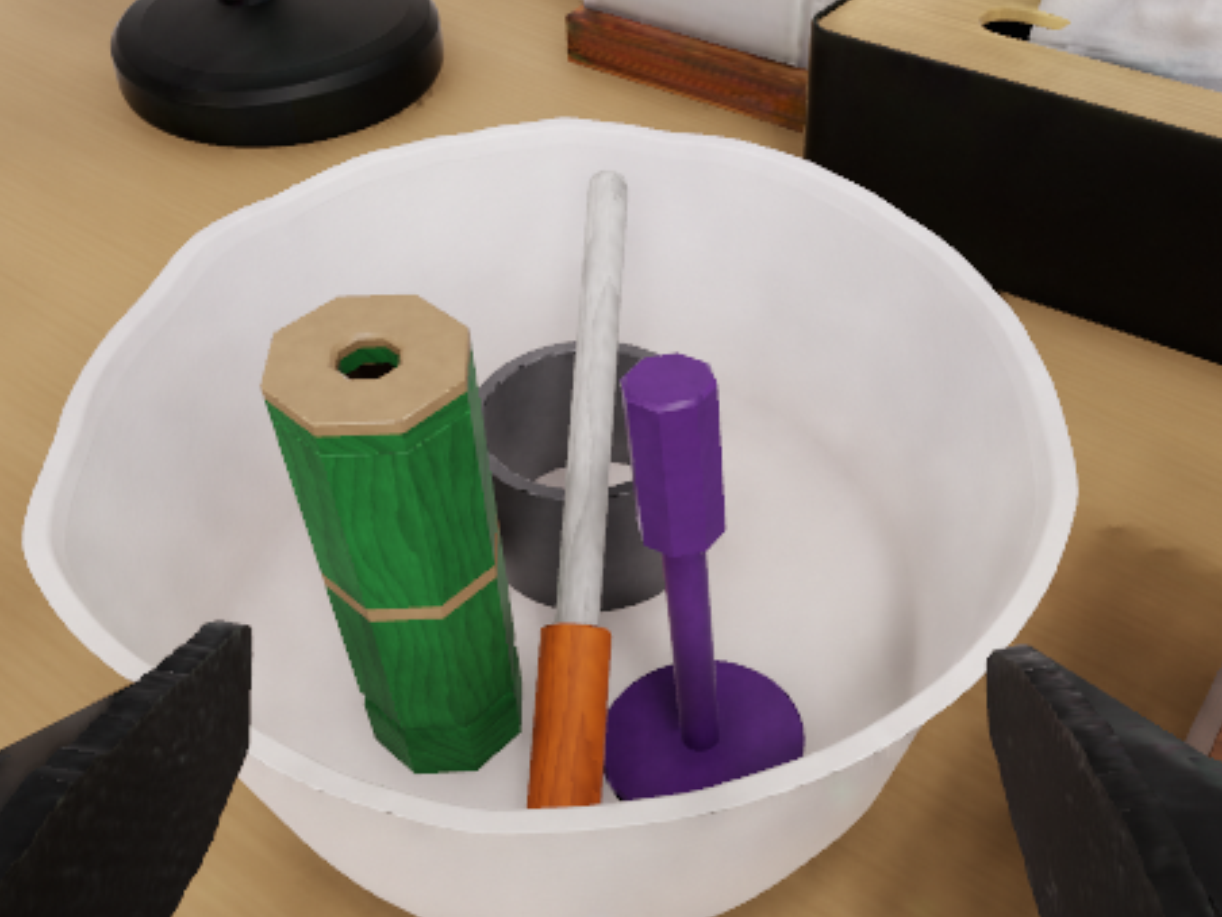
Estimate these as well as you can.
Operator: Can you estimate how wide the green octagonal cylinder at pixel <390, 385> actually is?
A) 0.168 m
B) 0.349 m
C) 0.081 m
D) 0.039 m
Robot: D)
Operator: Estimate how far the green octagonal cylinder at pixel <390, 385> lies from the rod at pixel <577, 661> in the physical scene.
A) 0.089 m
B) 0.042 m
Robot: A)
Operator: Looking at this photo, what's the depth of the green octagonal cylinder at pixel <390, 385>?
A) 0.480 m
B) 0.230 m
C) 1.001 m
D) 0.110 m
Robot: B)
